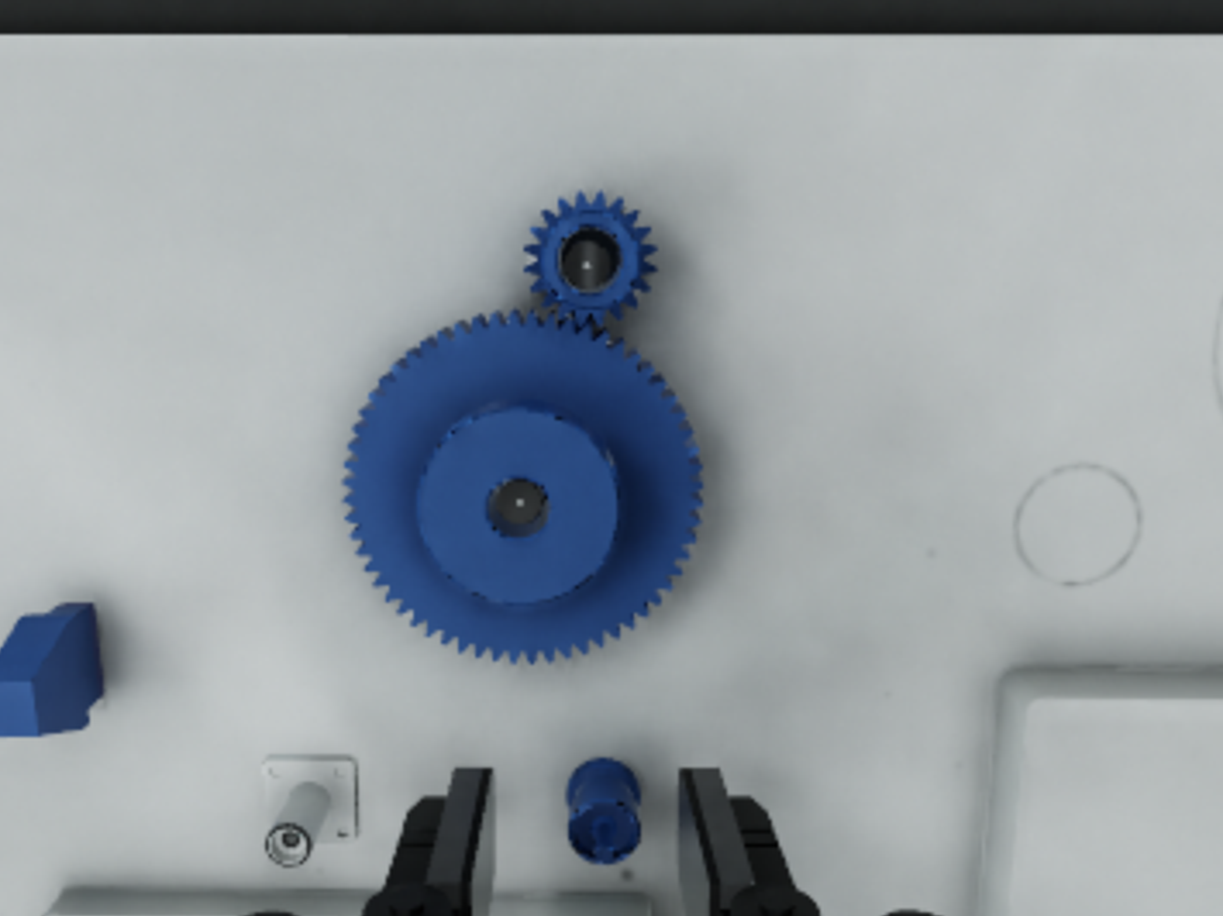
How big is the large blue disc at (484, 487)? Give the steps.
Actual size ~ 6.1 cm
Opposite edges: (348, 487), (701, 487)
Size in pixels = 701 - 348 = 353 px
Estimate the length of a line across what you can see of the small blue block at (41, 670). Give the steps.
Actual size ~ 2.2 cm
Opposite edges: (41, 613), (41, 736)
Size in pixels = 736 - 613 = 123 px
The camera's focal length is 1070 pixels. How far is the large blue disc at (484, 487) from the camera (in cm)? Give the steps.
Depth = focal length * actual size / size in pixels = 1070 * 6.1 / 353 = 18.5 cm
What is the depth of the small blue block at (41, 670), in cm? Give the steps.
Depth = focal length * actual size / size in pixels = 1070 * 2.2 / 123 = 19.1 cm
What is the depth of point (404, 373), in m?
0.18
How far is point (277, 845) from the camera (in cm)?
19.3
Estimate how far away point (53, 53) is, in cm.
18.2
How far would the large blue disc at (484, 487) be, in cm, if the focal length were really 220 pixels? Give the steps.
Depth = focal length * actual size / size in pixels = 220 * 6.1 / 353 = 3.8 cm
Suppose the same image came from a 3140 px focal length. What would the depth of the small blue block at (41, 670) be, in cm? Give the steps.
Depth = focal length * actual size / size in pixels = 3140 * 2.2 / 123 = 56.2 cm
